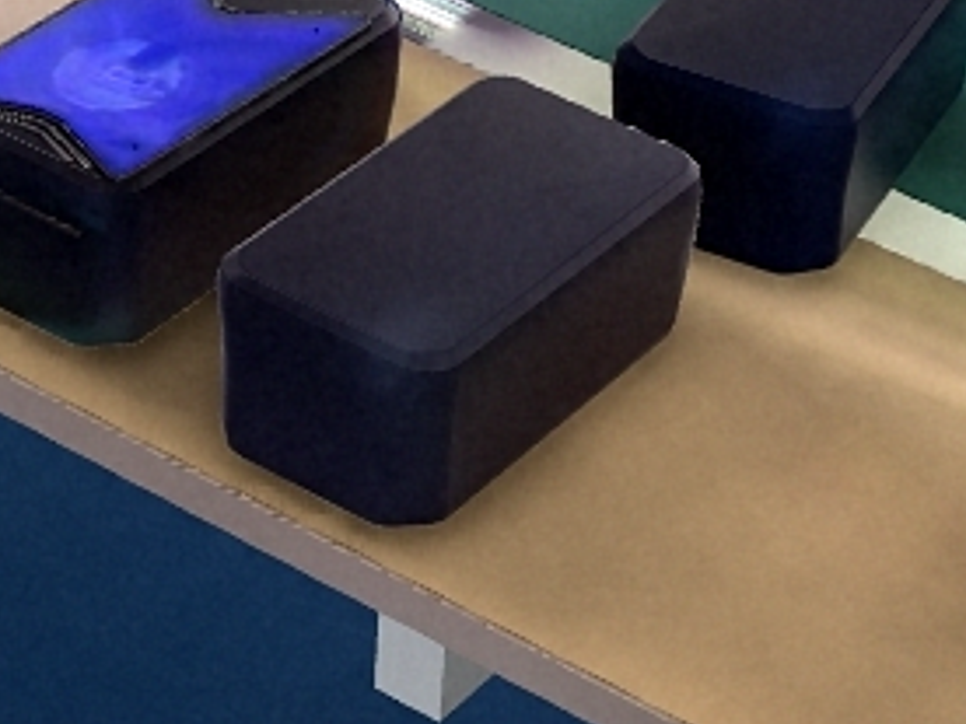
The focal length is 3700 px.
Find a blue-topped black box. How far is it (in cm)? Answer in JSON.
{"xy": [113, 232], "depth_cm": 179.5}
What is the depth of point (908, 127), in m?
2.011
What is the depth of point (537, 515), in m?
1.764
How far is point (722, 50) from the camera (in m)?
1.937
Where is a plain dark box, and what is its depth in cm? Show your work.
Position in the image: (372, 382)
Edges: (245, 461), (646, 133)
Size in pixels = √((646 - 245)² + (461 - 133)²) = 518 px
Real size ≈ 26.1 cm
Depth = focal length · real size / size in pixels = 3700 · 26.1 / 518 = 186.4 cm
